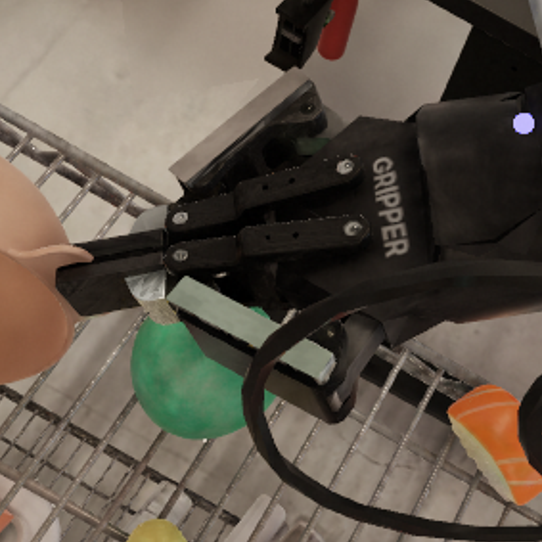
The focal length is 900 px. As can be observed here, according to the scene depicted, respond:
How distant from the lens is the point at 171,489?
0.945 metres

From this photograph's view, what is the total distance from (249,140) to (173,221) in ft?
0.130

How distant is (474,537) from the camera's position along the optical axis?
0.278 meters

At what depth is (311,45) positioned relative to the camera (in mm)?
578

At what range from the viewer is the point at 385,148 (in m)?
0.302

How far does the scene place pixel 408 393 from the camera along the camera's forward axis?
1.123 m

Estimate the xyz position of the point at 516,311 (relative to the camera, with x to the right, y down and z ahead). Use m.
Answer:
(0.079, 0.013, 0.282)

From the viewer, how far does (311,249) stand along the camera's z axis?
280 mm

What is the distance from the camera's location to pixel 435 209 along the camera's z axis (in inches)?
10.28

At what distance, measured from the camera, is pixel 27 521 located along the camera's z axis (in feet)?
2.574

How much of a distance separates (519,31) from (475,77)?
158mm

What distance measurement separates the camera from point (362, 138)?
30.8 cm

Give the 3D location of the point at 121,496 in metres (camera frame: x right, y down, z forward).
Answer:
(-0.066, 0.100, 0.402)

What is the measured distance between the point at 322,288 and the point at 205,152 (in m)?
0.068

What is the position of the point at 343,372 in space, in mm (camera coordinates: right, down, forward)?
(22, 30, 264)
